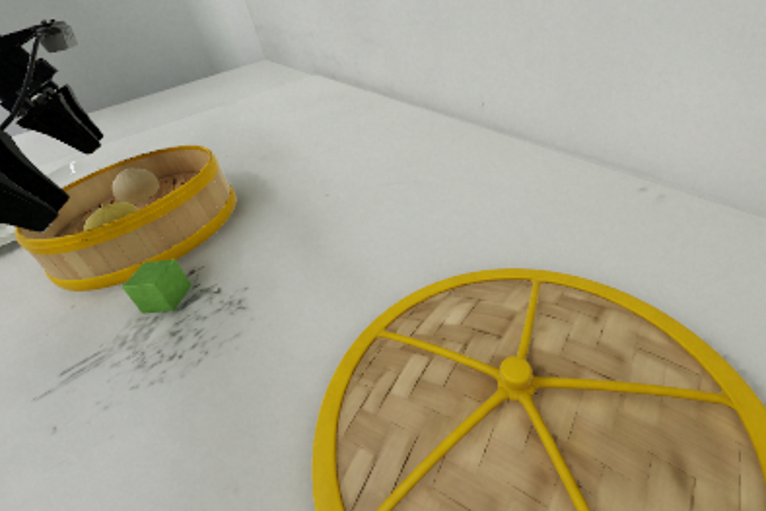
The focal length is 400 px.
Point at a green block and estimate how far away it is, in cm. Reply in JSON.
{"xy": [152, 280], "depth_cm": 34.0}
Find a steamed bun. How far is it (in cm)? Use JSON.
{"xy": [131, 193], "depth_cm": 49.9}
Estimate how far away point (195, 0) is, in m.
1.381
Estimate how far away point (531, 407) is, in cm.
17.8
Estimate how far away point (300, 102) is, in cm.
88.1
